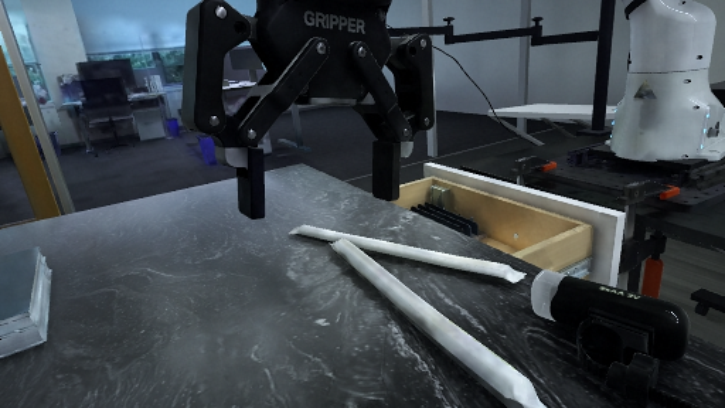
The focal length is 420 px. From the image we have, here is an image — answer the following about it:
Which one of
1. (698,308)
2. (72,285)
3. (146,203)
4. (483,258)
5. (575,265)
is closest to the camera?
(483,258)

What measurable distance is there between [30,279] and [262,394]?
24.2cm

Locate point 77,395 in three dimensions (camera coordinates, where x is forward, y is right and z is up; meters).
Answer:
(0.255, -0.172, -0.116)

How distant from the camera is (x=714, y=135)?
0.69m

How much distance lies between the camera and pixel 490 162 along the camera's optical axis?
949 mm

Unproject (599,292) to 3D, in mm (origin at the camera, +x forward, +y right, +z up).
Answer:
(248, 140, -52)

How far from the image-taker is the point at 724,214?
0.57 metres

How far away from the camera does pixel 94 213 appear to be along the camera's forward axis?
1.967 ft

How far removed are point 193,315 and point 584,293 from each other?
0.28 meters

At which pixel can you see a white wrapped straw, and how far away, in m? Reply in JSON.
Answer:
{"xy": [509, 388], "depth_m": 0.211}

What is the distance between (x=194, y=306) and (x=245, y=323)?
2.24 inches

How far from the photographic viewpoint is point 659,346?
0.23m

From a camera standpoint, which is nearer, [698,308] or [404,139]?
[404,139]

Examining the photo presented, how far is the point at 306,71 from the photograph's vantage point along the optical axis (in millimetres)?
213

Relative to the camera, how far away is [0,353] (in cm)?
29.4

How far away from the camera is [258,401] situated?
0.24 metres

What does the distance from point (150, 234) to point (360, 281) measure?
11.45 inches

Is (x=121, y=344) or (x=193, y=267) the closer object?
(x=121, y=344)
